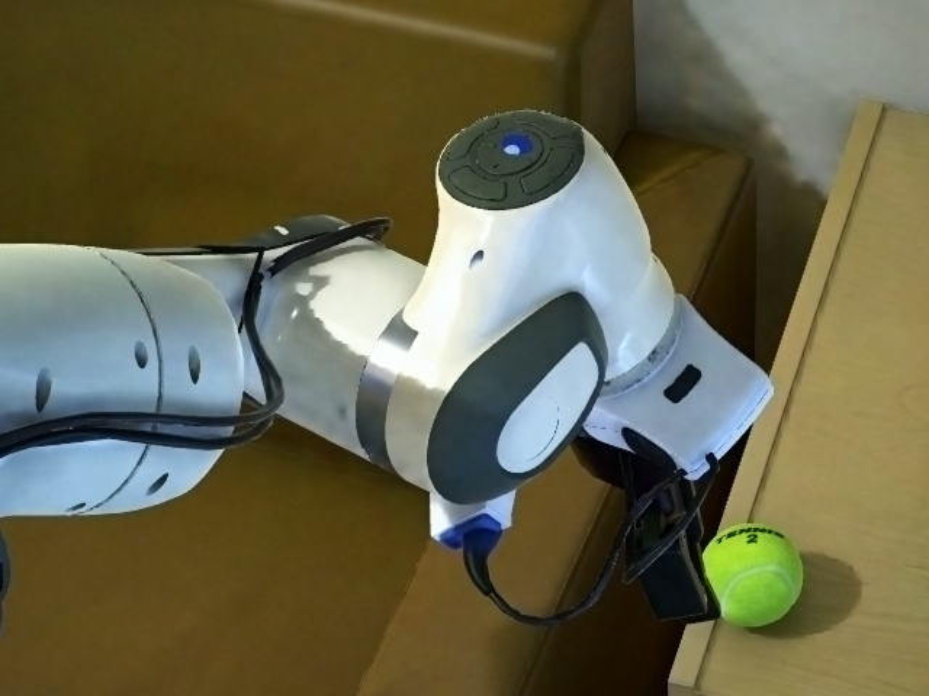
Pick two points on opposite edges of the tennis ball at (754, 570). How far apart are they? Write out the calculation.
True size ≈ 6.5 cm
Edge pixels: (737, 525), (773, 620)
Size in the image = √((773 - 737)² + (620 - 525)²) = 102 px
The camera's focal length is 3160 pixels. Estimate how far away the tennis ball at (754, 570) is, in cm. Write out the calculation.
Depth = focal length × true size / size in the image = 3160 × 6.5 / 102 = 201.4 cm
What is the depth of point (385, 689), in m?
2.078
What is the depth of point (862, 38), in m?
2.317
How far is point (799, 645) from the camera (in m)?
2.037
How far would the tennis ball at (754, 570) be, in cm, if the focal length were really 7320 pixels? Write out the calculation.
Depth = focal length × true size / size in the image = 7320 × 6.5 / 102 = 466.5 cm
